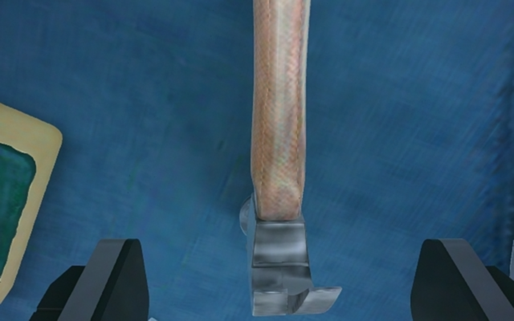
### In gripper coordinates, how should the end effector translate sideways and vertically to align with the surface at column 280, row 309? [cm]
right: 0.1 cm / down: 2.8 cm

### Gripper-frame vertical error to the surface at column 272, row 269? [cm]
down: 3.6 cm

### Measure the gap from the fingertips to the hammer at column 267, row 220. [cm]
5.5 cm

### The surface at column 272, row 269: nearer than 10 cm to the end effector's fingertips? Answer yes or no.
yes

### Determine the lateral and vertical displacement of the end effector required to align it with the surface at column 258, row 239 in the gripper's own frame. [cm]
left: 0.5 cm / down: 2.7 cm

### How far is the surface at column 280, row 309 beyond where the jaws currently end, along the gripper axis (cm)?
1.8 cm

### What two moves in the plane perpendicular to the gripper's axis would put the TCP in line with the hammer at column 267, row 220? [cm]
left: 0.2 cm / down: 2.2 cm

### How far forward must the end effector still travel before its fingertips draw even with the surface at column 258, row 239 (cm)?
4.8 cm

